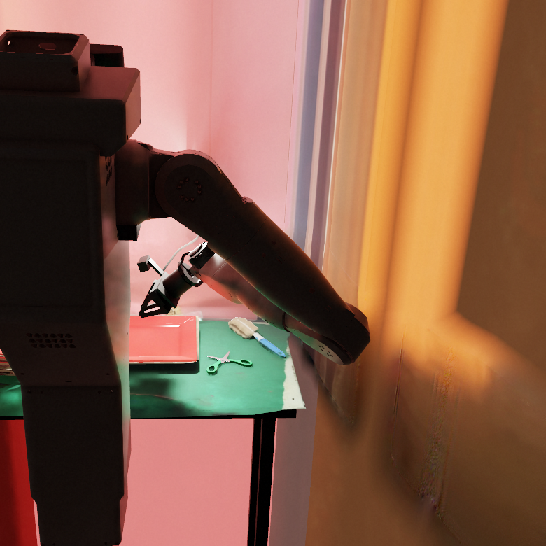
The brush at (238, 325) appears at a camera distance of 2.0 m.
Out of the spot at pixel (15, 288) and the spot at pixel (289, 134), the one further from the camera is the spot at pixel (289, 134).
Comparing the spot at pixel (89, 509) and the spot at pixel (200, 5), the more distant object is the spot at pixel (200, 5).
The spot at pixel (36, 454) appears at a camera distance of 1.4 m.
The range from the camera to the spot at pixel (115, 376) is 1.3 m.
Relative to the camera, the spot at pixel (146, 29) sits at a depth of 1.8 m.
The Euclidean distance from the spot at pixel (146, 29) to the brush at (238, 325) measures 0.8 m.
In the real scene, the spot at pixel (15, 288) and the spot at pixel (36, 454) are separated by 0.5 m, point to point.
